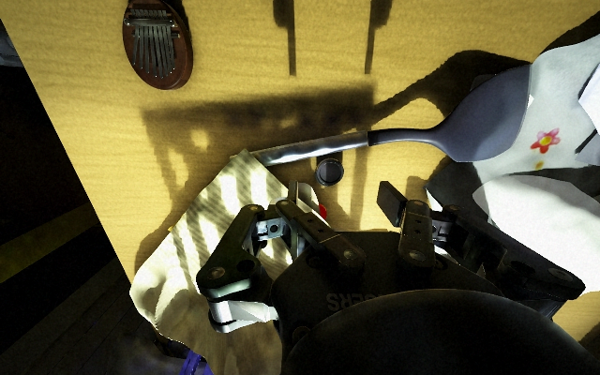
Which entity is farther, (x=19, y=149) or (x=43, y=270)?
(x=19, y=149)

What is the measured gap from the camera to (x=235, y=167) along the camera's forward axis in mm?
206

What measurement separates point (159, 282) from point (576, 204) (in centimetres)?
53.2

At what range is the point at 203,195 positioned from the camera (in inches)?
8.59

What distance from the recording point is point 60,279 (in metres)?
0.849

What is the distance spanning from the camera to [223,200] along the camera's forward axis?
222 mm

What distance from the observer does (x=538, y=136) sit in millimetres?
216

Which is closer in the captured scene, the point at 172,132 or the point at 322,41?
the point at 322,41

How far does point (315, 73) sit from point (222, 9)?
0.326ft

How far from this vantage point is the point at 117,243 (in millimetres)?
290

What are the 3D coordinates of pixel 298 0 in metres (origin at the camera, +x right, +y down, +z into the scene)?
(-0.001, -0.167, 0.170)

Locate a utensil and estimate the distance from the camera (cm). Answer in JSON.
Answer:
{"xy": [503, 107], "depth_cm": 19.2}

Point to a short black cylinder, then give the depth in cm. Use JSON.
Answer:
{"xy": [328, 169], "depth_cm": 22.4}

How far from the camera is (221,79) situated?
0.645 feet

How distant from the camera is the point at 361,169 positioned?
0.237 meters

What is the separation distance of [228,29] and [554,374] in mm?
254

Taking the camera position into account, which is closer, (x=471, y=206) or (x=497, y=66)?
(x=497, y=66)

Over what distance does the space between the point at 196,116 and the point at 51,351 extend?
100.7cm

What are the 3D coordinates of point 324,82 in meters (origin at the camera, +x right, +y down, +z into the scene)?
(0.026, -0.109, 0.197)
